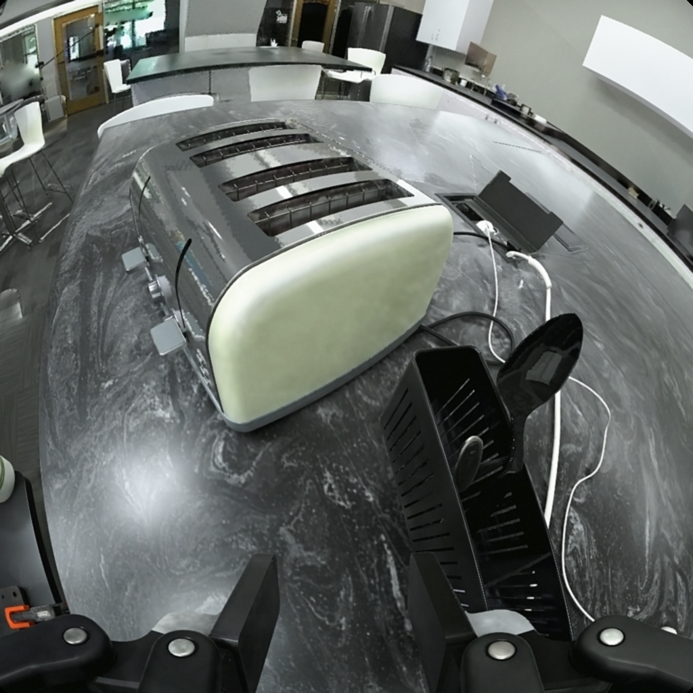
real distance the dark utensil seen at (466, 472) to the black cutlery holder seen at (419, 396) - 62 mm
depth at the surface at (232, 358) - 199 mm
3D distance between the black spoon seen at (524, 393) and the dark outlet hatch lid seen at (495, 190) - 609 mm
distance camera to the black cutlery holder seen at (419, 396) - 223 mm
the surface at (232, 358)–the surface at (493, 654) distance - 194 mm
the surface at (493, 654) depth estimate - 33 mm
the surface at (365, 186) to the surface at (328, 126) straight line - 748 mm
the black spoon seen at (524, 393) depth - 209 mm
